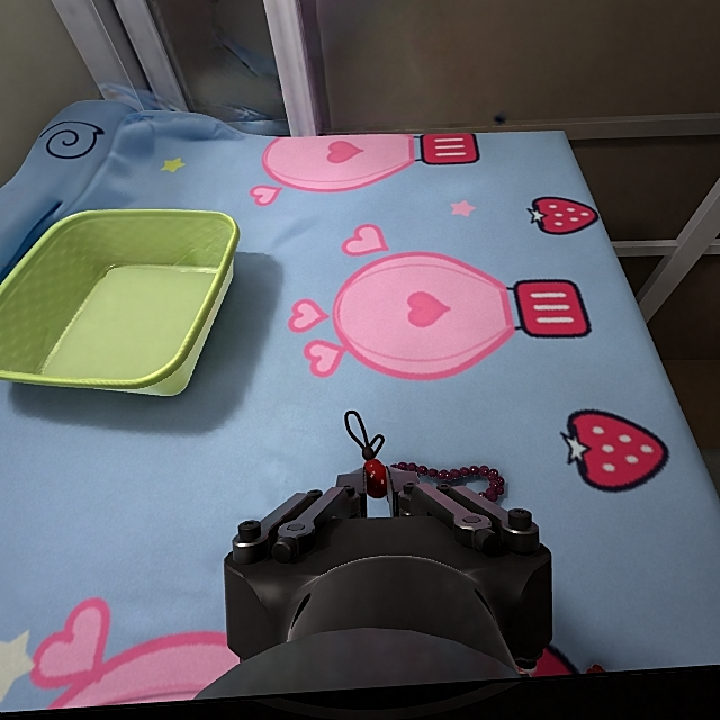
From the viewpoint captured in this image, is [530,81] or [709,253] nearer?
[530,81]

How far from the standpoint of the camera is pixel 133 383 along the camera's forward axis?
279mm

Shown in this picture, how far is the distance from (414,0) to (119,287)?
48.4 centimetres

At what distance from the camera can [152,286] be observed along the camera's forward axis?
406 mm

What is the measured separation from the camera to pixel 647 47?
1.771ft

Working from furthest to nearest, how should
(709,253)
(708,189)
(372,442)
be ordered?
(709,253) → (708,189) → (372,442)

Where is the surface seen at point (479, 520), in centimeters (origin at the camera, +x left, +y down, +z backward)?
(-3.5, 4.7, -12.3)

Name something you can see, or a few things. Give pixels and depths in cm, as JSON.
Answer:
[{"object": "red charm", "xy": [368, 453], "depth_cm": 23.1}, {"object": "dark purple bead bracelet", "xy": [497, 491], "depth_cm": 27.5}, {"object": "green plastic basket", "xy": [144, 335], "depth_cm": 37.2}]

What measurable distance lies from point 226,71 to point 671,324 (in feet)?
3.502

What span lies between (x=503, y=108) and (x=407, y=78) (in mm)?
147

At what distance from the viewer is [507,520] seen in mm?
120

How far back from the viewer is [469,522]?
122 mm

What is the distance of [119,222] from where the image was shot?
396mm

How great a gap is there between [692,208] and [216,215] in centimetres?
80.7

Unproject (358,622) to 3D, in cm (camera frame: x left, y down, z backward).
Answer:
(0.0, 4.6, -7.3)

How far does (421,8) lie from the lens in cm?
51.6

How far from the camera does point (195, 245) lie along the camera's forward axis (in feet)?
1.307

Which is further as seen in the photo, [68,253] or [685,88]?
[685,88]
